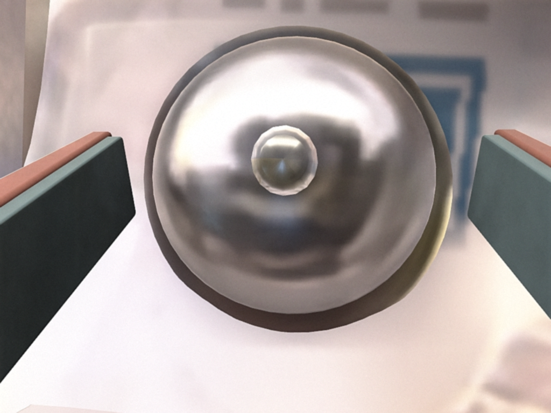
The camera is separated from the spot at pixel [196, 150] by 9 centimetres.
Along the camera's viewing axis, the silver service bell at [311, 207] is 9 centimetres out.
The estimated depth of the spot at pixel [228, 376] from the camera is 12 centimetres.
In camera coordinates, the spot at pixel [316, 120] has a depth of 8 centimetres.
From the camera's viewpoint, the farther of the spot at pixel [23, 314] and the spot at pixel [314, 276] is the spot at pixel [314, 276].
Along the camera's viewing axis, the spot at pixel [267, 141] is 7 centimetres out.
